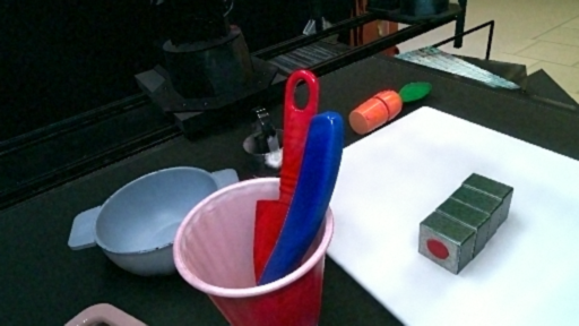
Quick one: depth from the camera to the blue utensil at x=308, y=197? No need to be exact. 23cm.
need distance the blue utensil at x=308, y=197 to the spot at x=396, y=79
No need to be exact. 47cm.
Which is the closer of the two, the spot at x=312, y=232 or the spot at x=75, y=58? The spot at x=312, y=232.
